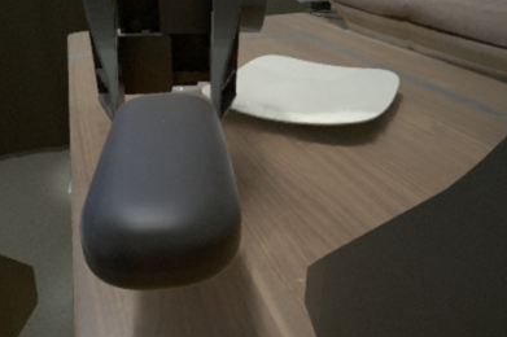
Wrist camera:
The glasses case at pixel (165,144): still ahead of the fingertips after they advance 70 mm in the direction they face? -> yes
how much to nudge the hand left or right for pixel (384,185)
[millimeters] -> right: 160 mm
How much does the wrist need to advance for the fingertips to be even with pixel (384,185), in millimeters? -> 222 mm
